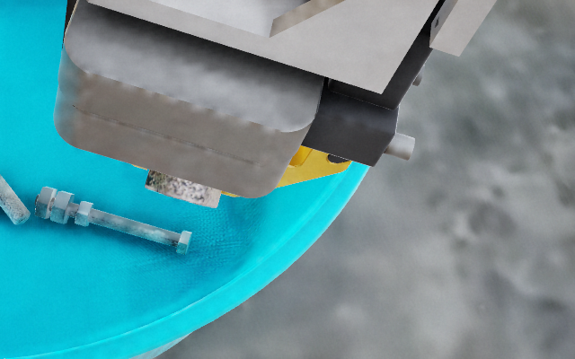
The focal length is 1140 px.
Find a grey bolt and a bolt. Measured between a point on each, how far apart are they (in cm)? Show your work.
Grey bolt: pixel (84, 214), depth: about 48.8 cm
Bolt: pixel (13, 202), depth: about 49.0 cm
Gap in the image plane: about 3.2 cm
Depth gap = 49.0 - 48.8 = 0.2 cm
Total distance = sqrt(gap in the image plane^2 + depth gap^2) = sqrt(3.2^2 + 0.2^2) = 3.2 cm
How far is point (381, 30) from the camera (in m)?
0.173
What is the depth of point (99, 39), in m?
0.179
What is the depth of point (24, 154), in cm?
51.2
